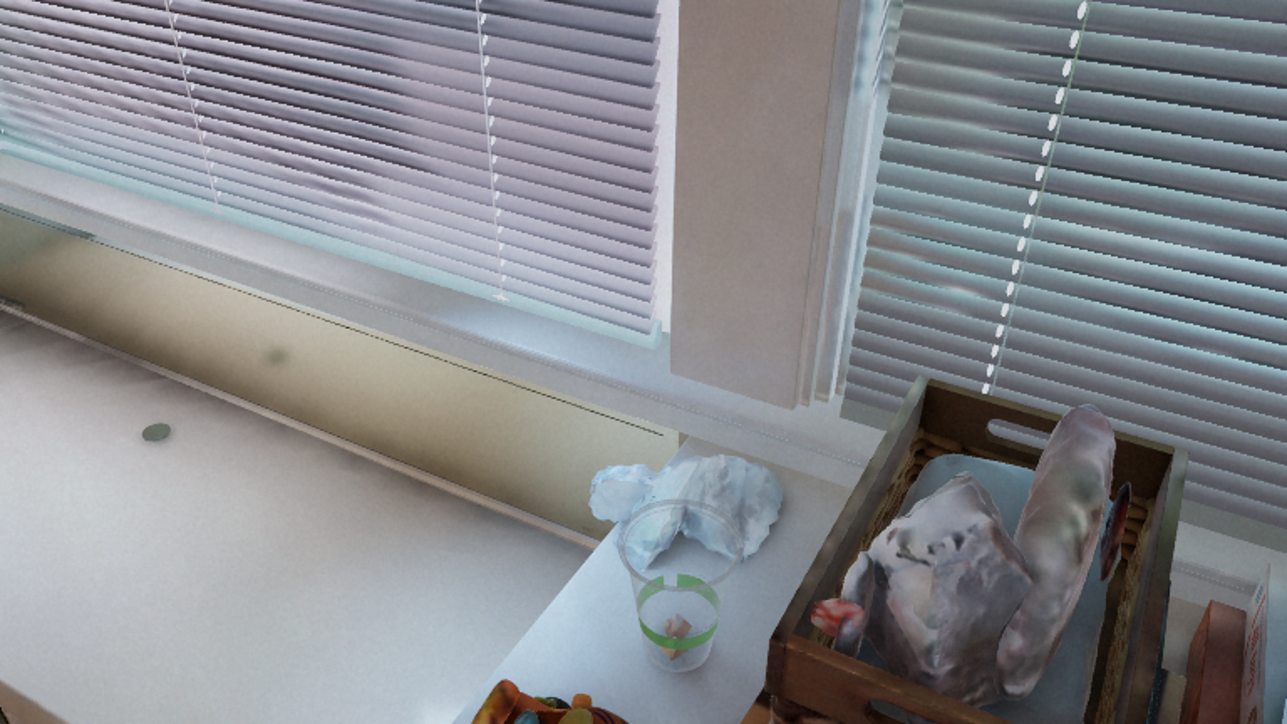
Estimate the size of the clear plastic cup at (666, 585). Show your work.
Actual size ≈ 11.9 cm
Edge pixels: (645, 648), (695, 501)
Size in pixels = √((695 - 645)² + (648 - 501)²) = 155 px
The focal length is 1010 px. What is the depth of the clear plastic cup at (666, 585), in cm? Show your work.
Depth = focal length × actual size / size in pixels = 1010 × 11.9 / 155 = 77.5 cm
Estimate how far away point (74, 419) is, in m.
1.36
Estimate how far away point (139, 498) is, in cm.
123.5
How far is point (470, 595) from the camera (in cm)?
111.3
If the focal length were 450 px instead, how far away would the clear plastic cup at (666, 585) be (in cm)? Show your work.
Depth = focal length × actual size / size in pixels = 450 × 11.9 / 155 = 34.5 cm
